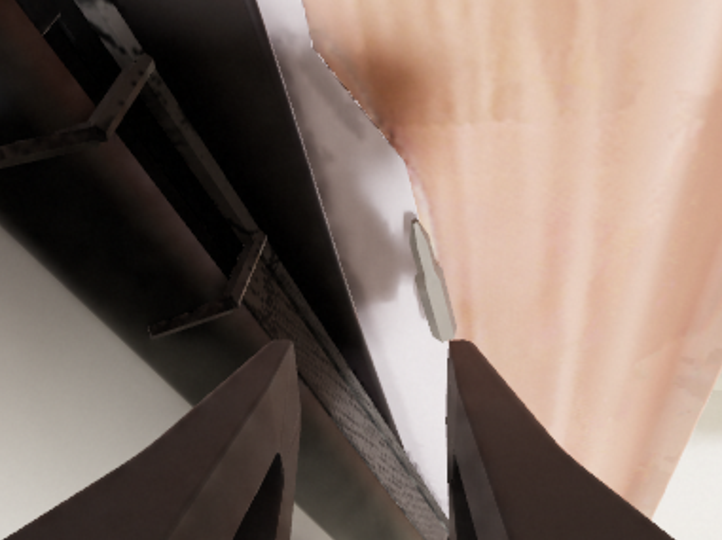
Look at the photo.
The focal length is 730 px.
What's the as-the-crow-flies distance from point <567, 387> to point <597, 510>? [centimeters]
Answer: approximately 8.1 cm
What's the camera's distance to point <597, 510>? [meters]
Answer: approximately 0.052 m
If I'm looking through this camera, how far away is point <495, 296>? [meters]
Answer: approximately 0.113 m
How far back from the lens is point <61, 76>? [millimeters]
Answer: approximately 73 mm
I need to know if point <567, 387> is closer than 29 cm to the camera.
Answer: yes
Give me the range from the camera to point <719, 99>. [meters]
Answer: approximately 0.074 m
